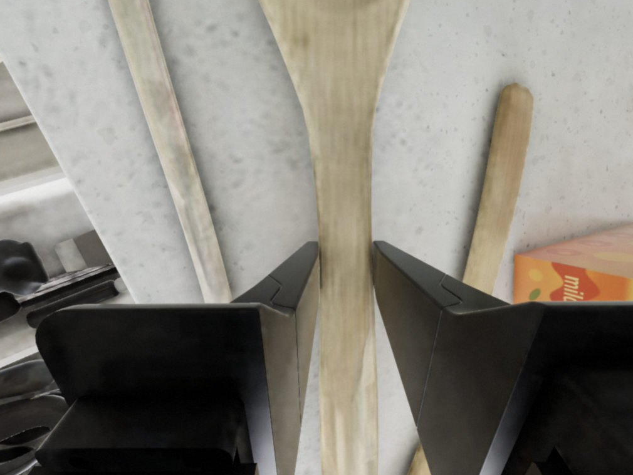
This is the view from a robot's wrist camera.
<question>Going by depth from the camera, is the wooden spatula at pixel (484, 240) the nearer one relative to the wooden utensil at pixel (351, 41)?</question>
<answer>No</answer>
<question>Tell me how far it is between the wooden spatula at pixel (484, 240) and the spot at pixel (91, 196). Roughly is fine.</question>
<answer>17 cm</answer>
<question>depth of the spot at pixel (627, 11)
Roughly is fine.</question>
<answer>19 cm</answer>
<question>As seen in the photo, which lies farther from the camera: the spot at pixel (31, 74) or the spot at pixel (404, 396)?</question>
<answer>The spot at pixel (404, 396)</answer>
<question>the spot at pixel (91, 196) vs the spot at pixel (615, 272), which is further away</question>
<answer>The spot at pixel (615, 272)</answer>
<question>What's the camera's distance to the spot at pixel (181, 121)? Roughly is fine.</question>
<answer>10 cm</answer>
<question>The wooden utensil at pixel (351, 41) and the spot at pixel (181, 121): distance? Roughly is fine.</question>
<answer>6 cm</answer>
